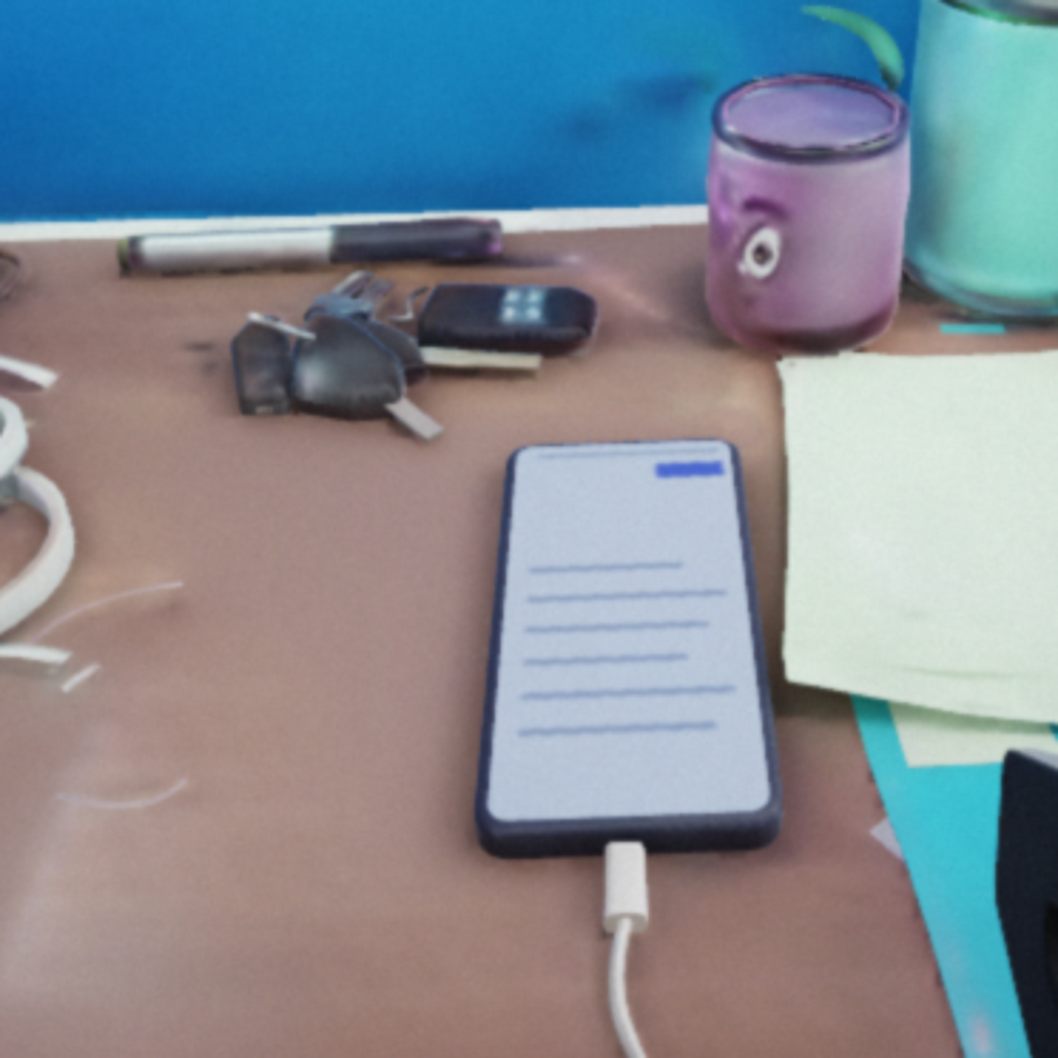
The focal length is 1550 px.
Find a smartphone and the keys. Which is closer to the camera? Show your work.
Smartphone: pixel (629, 732), depth ≈ 39.8 cm
Keys: pixel (379, 362), depth ≈ 54.1 cm
Compare the depths: 39.8 < 54.1
Closer: smartphone
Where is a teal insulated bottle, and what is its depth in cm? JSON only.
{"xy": [999, 109], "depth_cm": 54.1}
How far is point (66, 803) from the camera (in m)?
0.396
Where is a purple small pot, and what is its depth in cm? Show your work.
Location: (794, 254)
Edge pixels: (708, 241), (901, 247)
Apparent size = √((901 − 708)² + (247 − 241)²) = 193 px
Actual size ≈ 6.9 cm
Depth = focal length × actual size ÷ apparent size = 1550 × 6.9 ÷ 193 = 55.4 cm
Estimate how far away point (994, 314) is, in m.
0.588
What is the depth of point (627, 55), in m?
0.631
